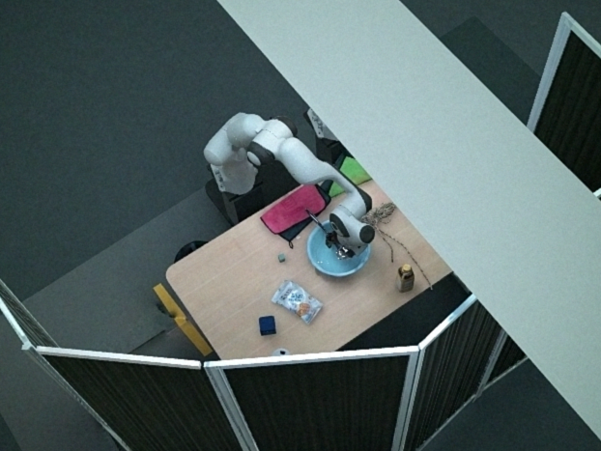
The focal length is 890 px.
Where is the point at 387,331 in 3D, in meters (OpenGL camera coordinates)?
(0.420, -0.511, -4.278)

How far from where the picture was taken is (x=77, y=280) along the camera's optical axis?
448.5cm

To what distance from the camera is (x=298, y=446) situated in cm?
327.4

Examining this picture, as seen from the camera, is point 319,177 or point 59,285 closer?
point 319,177

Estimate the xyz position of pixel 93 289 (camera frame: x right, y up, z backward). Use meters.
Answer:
(-1.039, -0.320, -4.459)

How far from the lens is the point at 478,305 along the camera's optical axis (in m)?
2.601

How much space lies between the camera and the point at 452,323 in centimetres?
248.7

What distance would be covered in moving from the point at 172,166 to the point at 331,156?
1.116 meters

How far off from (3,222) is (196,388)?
8.043 ft

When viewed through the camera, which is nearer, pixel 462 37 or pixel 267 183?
pixel 267 183

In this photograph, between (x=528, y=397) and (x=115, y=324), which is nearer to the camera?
(x=528, y=397)

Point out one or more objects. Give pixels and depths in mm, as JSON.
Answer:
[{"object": "bottle", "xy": [402, 282], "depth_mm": 3497}]

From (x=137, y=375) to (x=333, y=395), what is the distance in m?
0.598

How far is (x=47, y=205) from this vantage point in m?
4.693

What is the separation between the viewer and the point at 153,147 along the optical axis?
482.4 cm

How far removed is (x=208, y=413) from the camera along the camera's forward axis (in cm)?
287.0

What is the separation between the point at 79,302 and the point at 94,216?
483mm

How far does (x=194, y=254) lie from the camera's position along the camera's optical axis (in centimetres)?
373.9
